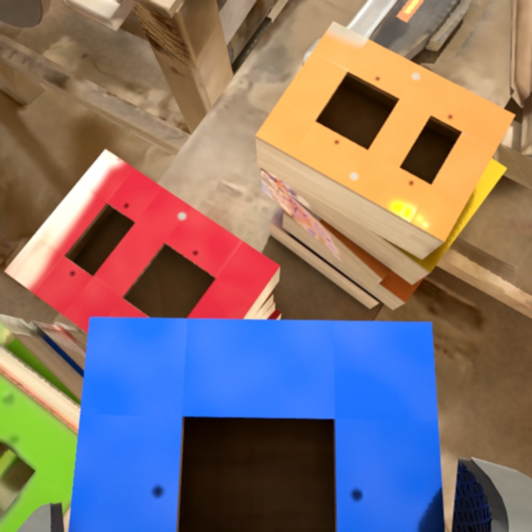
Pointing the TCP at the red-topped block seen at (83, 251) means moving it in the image up.
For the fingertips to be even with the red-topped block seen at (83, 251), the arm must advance 163 mm.
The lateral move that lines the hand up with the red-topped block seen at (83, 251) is 103 mm left.
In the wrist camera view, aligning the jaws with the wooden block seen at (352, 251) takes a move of 58 mm right and 29 mm up.
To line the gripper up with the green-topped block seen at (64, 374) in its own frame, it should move 115 mm left and 34 mm down.
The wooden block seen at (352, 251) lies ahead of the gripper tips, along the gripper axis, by 202 mm.
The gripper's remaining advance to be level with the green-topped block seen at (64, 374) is 150 mm.
